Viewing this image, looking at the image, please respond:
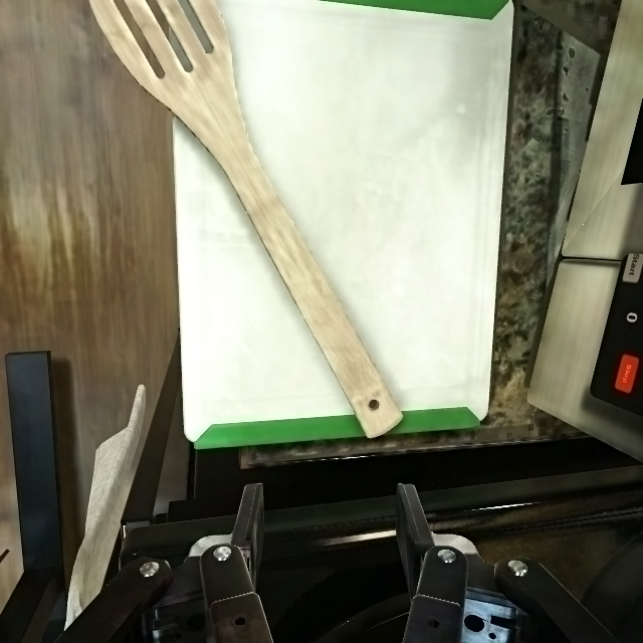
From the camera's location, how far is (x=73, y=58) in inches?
40.12

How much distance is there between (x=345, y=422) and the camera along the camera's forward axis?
0.333 m

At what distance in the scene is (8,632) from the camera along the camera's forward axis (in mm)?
905

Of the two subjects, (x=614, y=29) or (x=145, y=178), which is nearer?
(x=614, y=29)

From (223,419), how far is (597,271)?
241 mm

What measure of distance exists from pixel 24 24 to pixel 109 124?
0.225 m

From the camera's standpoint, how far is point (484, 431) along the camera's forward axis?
368 millimetres

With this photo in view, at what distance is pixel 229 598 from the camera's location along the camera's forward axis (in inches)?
4.86

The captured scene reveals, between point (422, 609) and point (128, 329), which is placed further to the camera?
point (128, 329)

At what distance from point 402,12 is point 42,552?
1.199 meters

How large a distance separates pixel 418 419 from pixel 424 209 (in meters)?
0.137

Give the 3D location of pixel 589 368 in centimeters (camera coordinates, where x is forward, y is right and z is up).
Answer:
(30.3, 15.7, -2.7)

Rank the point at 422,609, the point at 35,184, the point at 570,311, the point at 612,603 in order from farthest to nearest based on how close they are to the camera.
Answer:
the point at 35,184
the point at 612,603
the point at 570,311
the point at 422,609

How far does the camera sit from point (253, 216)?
0.294m

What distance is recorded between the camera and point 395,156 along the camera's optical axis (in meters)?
0.312

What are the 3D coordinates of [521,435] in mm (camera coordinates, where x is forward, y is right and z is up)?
(375, 145, -83)

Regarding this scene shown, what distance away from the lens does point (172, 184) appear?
3.596 feet

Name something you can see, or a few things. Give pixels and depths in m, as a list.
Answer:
- wooden slotted spatula (211, 79): 0.277 m
